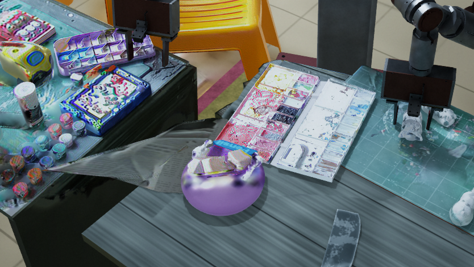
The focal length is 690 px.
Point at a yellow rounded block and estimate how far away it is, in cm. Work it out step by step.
Pixel: (23, 60)
Endpoints: (1, 65), (53, 65)
Apparent span = 53 - 1 = 52 px
True span ≈ 14.4 cm
Depth = focal length * true span / apparent span = 690 * 14.4 / 52 = 191.1 cm
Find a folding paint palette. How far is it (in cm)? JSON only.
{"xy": [279, 110], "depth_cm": 163.2}
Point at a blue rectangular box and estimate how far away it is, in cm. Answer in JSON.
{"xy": [104, 110], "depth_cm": 181.0}
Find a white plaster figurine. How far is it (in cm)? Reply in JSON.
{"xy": [459, 213], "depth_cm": 137.7}
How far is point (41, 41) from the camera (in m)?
2.053
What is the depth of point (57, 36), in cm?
209.4
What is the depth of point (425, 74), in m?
1.462
